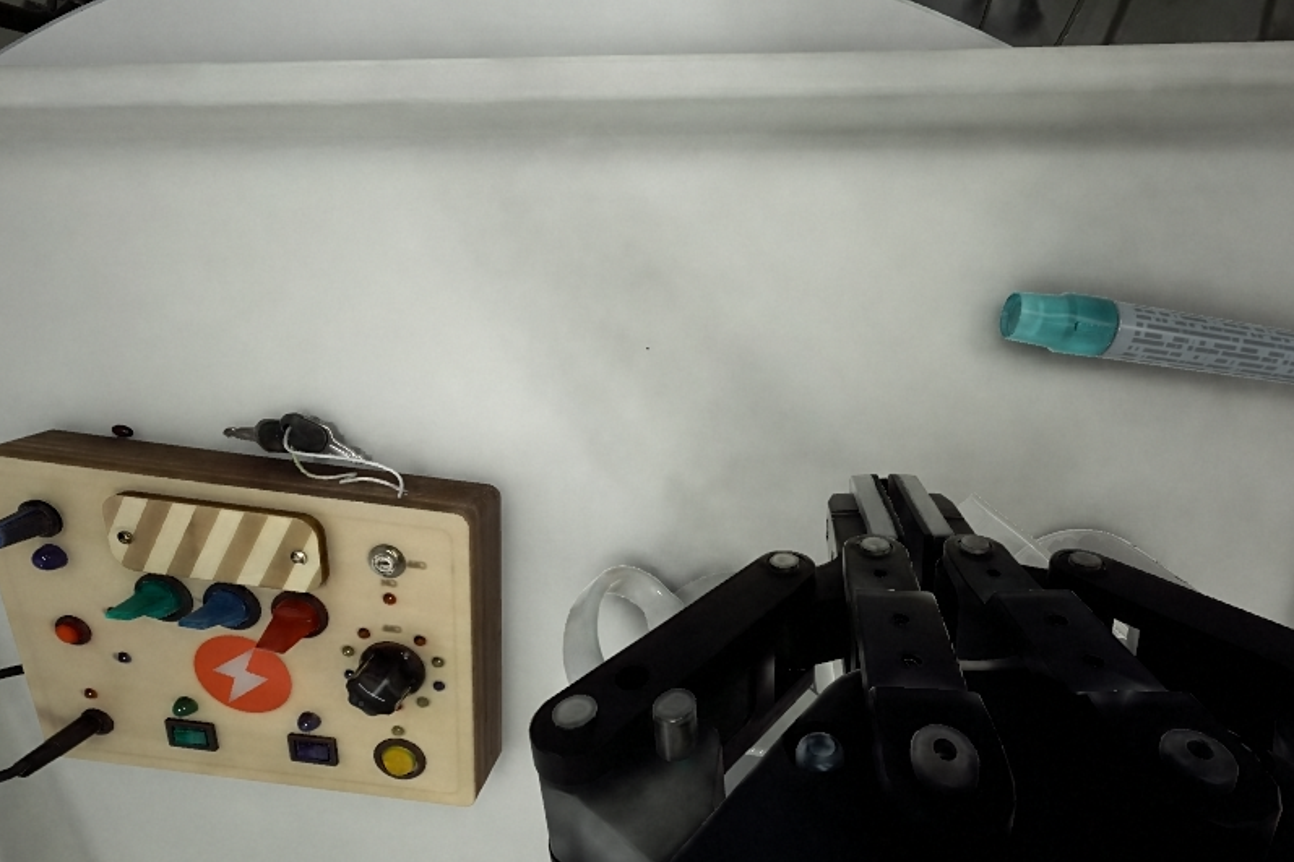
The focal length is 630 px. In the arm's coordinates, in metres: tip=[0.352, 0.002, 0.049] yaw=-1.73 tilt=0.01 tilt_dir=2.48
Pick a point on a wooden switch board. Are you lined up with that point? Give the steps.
Wooden switch board: pixel (382, 663)
Where the gripper would land: (839, 410)
Gap right in the picture ≈ -0.185 m
Gap up in the picture ≈ -0.091 m
Picture right, in the arm's axes = (cos(yaw), sin(yaw)) = (cos(-1.73), sin(-1.73)) = (-0.159, -0.987)
Picture up, in the arm's axes = (-sin(yaw), cos(yaw)) = (0.987, -0.159)
Move = gap right × picture right + gap up × picture up = -0.185 × (-0.159, -0.987) + (-0.091) × (0.987, -0.159) = (-0.060, 0.197) m
New position = tip + move = (0.352, 0.002) + (-0.060, 0.197) = (0.292, 0.199) m
Length of the move = √((-0.060)² + 0.197²) = 0.206 m
Lined up (within 0.02 m)? 0.206 ≥ 0.02, so no
